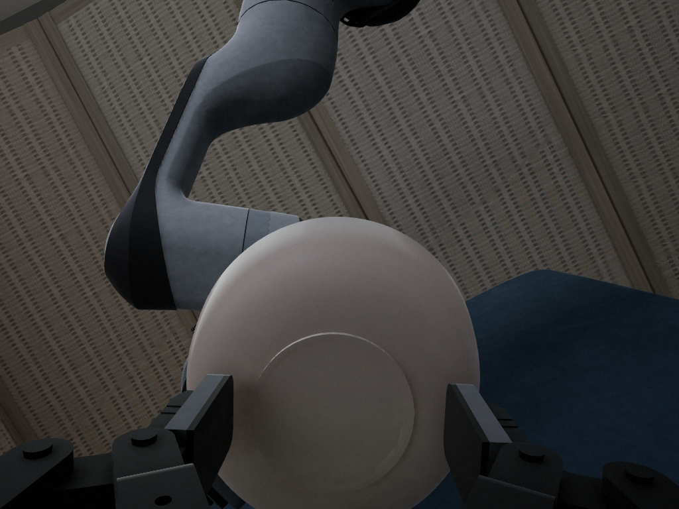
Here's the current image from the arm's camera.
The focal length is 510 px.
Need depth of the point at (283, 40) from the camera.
49.1cm
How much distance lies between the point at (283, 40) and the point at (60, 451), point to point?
46.3cm
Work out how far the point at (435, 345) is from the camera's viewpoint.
15.9cm
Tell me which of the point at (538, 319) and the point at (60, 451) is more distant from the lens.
the point at (538, 319)
